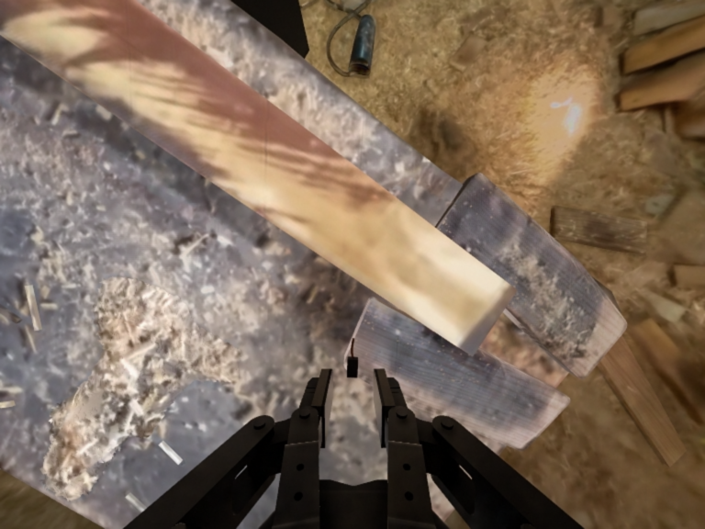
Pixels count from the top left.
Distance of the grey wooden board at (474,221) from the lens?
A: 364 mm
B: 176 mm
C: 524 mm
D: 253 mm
B
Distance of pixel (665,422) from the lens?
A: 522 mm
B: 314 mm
A
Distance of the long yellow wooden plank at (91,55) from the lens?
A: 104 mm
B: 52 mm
A
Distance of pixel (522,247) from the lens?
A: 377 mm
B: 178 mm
B
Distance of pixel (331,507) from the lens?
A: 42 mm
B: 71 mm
B
